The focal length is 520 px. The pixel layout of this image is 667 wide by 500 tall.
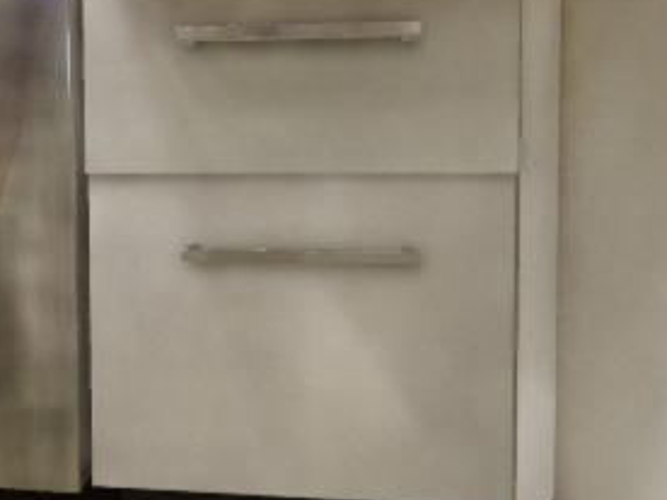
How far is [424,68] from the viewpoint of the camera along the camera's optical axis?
0.513 meters

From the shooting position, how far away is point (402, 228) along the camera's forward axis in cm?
54.9

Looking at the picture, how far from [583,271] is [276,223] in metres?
0.289

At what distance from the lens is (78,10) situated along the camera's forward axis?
49.2cm

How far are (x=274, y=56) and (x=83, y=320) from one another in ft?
1.181

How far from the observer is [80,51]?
0.505 meters

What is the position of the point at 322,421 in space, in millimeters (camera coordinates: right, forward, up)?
(-22, 582, -171)

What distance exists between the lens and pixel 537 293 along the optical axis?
565 mm

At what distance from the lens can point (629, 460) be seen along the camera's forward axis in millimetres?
463

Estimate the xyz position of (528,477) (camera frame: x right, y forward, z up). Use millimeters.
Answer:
(185, 599, -218)

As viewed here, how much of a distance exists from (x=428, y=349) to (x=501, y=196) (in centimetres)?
17.3

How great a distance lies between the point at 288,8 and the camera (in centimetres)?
49.4

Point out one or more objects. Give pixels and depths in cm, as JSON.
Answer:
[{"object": "drawer", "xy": [196, 59], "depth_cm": 49.7}]

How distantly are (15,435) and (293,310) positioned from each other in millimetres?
346

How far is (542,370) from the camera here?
22.81 inches
